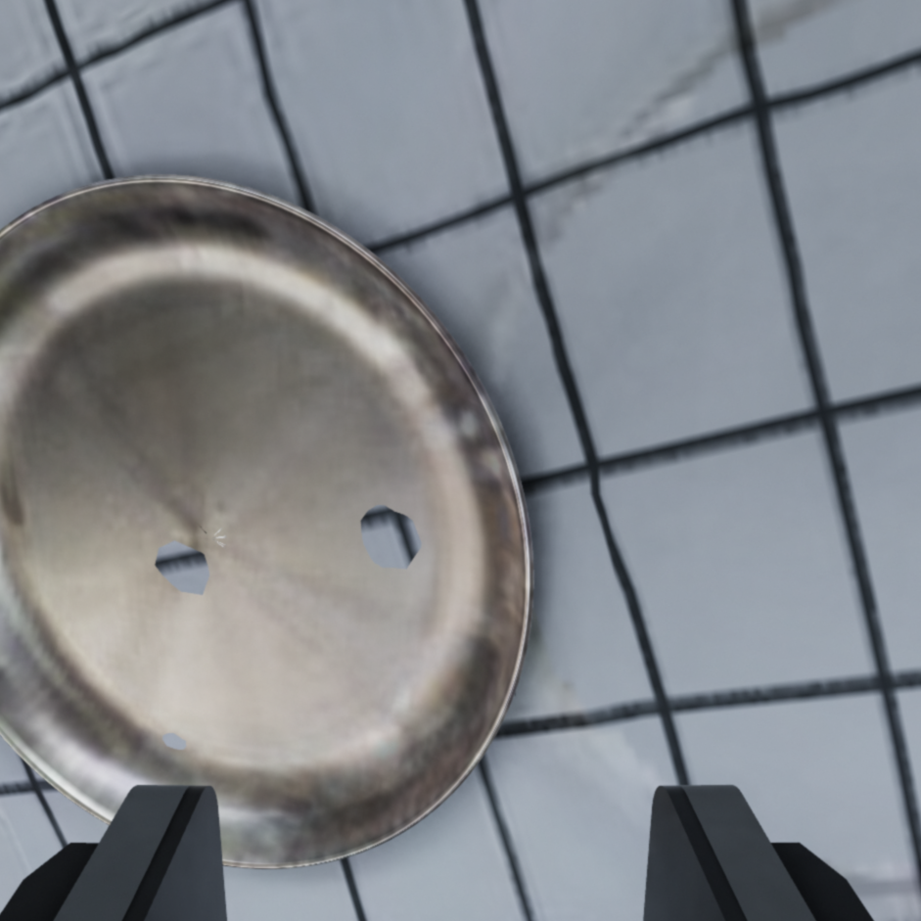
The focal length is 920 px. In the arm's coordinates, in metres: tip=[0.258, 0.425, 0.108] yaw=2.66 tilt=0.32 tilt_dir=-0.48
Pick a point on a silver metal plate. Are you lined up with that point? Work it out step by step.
Silver metal plate: pixel (81, 379)
Where the gripper would land: (592, 575)
Gap right in the image ≈ -0.105 m
Gap up in the image ≈ 0.031 m
Image right, in the arm's axes = (cos(yaw), sin(yaw)) = (cos(2.66), sin(2.66)) = (-0.886, 0.463)
Image up, in the arm's axes = (-sin(yaw), cos(yaw)) = (-0.463, -0.886)
Move = gap right × image right + gap up × image up = -0.105 × (-0.886, 0.463) + 0.031 × (-0.463, -0.886) = (0.079, -0.076) m
New position = tip + move = (0.258, 0.425) + (0.079, -0.076) = (0.337, 0.349) m
Length of the move = √(0.079² + (-0.076)²) = 0.110 m
Lined up (within 0.02 m)? 0.110 ≥ 0.02, so no
